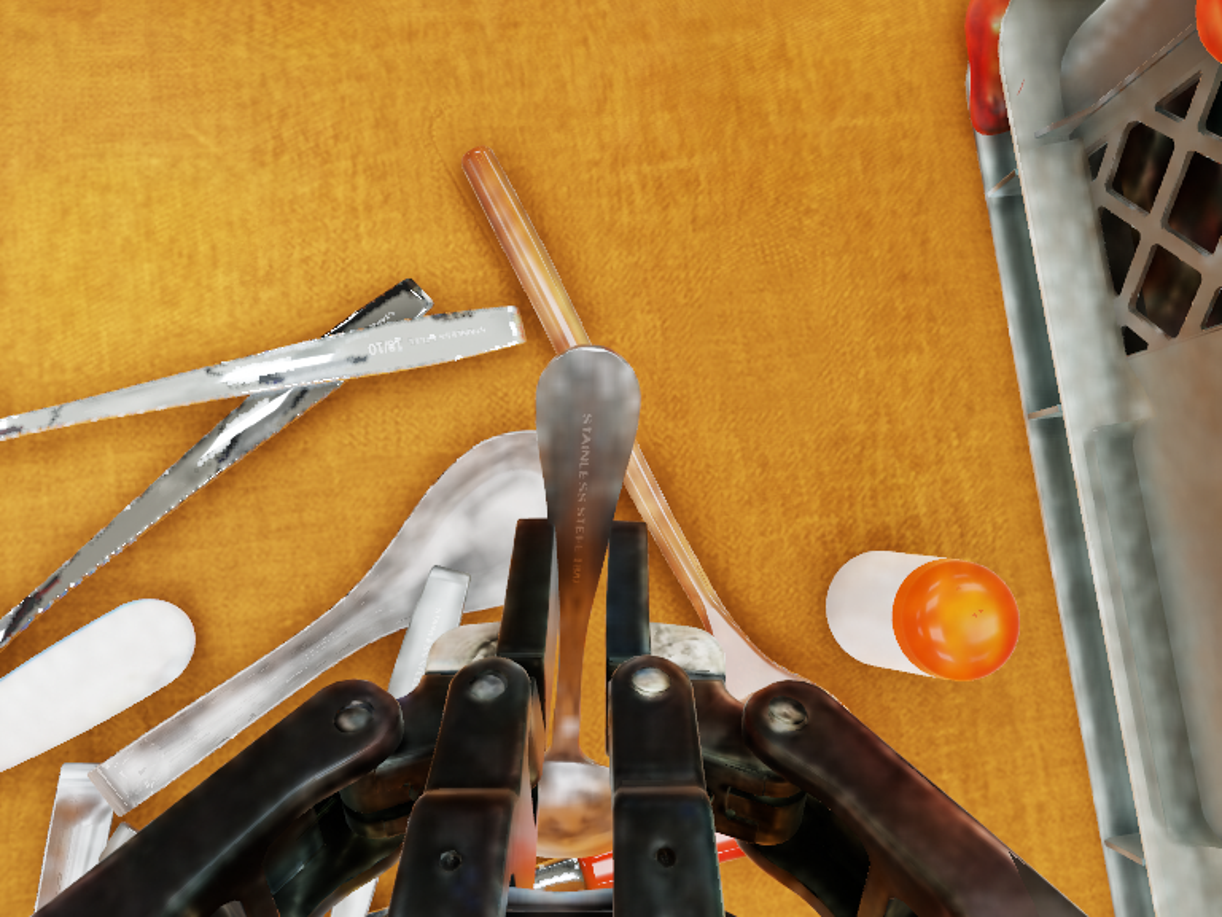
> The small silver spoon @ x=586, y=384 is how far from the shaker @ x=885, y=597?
11.3 cm
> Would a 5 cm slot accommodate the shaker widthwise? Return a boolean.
True
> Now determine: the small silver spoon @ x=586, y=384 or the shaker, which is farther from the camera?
The shaker
